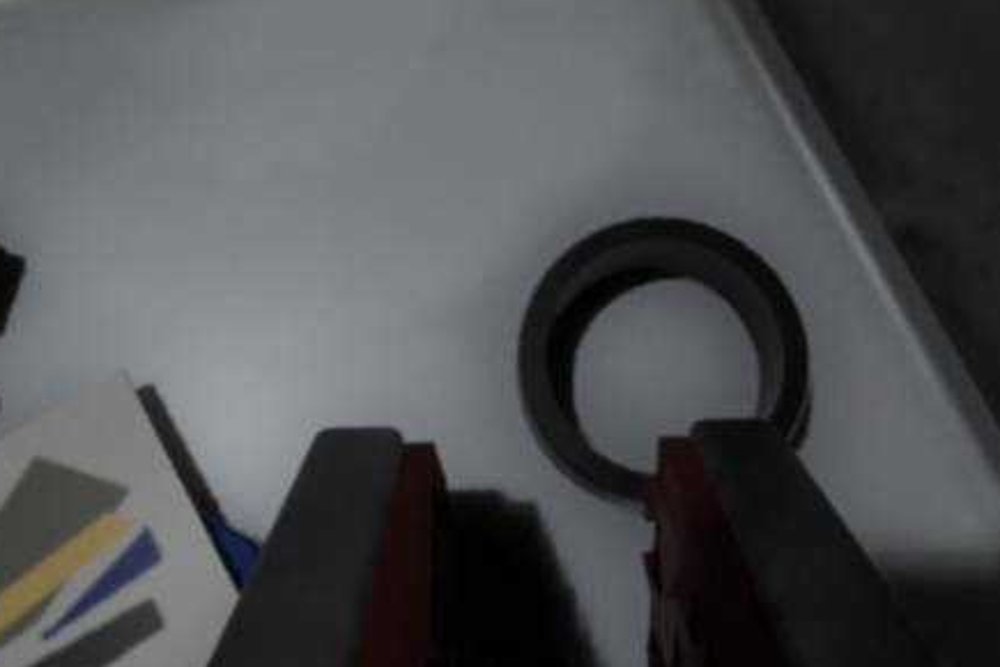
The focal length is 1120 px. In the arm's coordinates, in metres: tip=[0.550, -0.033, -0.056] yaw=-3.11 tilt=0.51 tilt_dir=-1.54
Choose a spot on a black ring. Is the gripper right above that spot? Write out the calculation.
Black ring: pixel (789, 369)
Spot straight below the gripper: (539, 560)
Error right in the picture ≈ 0.018 m
Error up in the picture ≈ 0.013 m
Picture right, in the arm's axes = (cos(yaw), sin(yaw)) = (cos(-3.11), sin(-3.11)) = (-1.000, -0.032)
Picture up, in the arm's axes = (-sin(yaw), cos(yaw)) = (0.032, -1.000)
Move = error right · picture right + error up · picture up = 0.018 · (-1.000, -0.032) + 0.013 · (0.032, -1.000) = (-0.018, -0.014) m
New position = tip + move = (0.550, -0.033) + (-0.018, -0.014) = (0.532, -0.047) m
Length of the move = √((-0.018)² + (-0.014)²) = 0.023 m
Lined up (within 0.02 m)? 0.023 ≥ 0.02, so no
